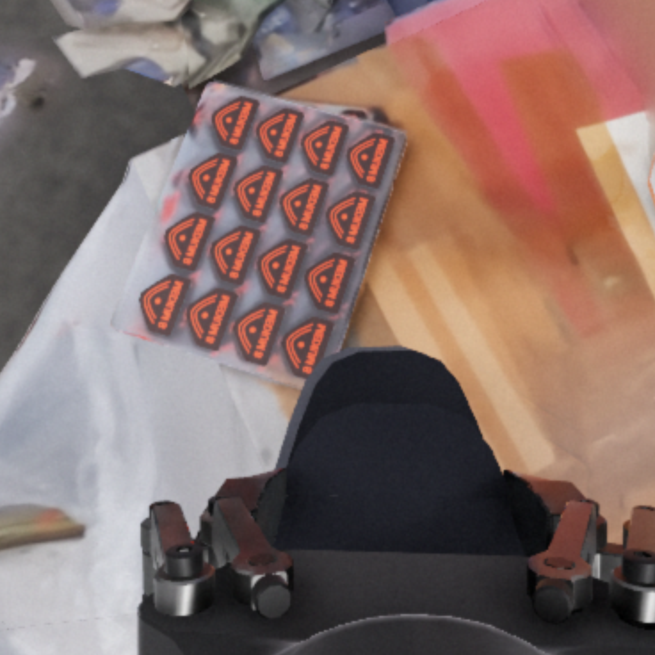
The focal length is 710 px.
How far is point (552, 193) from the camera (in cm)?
45.9
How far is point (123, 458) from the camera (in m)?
0.679
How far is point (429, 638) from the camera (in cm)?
8.8
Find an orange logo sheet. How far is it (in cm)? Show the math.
Pixel: (228, 246)
Opposite edges: (217, 362), (301, 101)
Size in pixels = √((301 - 217)² + (362 - 101)²) = 274 px
Actual size ≈ 17.9 cm
Distance = focal length × actual size / size in pixels = 710 × 17.9 / 274 = 46.4 cm
